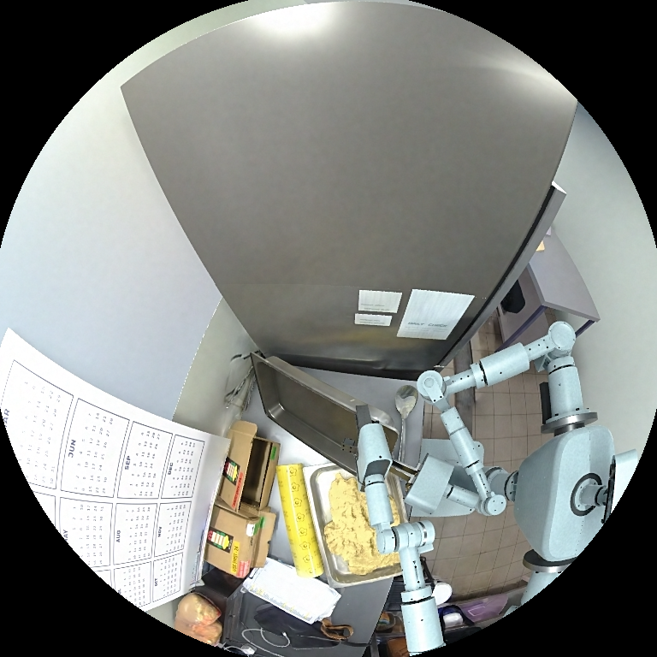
depth of the yellow cling film roll seen at (292, 496) (centimetres)	64.8
depth at the steel fridge seen at (319, 221) (centimetres)	40.4
depth at the metal spoon seen at (403, 394) (centimetres)	88.5
the metal tray seen at (320, 476) distance from lens (centimetres)	76.5
sensor-to-cardboard box seen at (232, 529) distance (centimetres)	53.2
